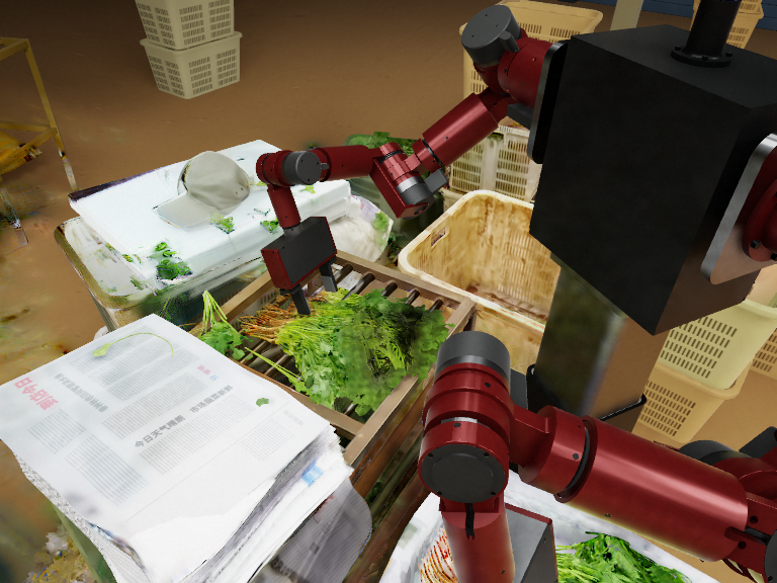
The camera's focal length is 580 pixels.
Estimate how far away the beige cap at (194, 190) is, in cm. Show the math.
True size ≈ 23.0 cm
Edges: (156, 209), (240, 168)
Size in the image = √((240 - 156)² + (209 - 168)²) = 93 px
Depth = focal length × true size / size in the image = 580 × 23.0 / 93 = 143.4 cm
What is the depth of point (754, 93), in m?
0.631
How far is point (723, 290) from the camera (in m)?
0.808
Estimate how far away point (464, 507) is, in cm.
38.1
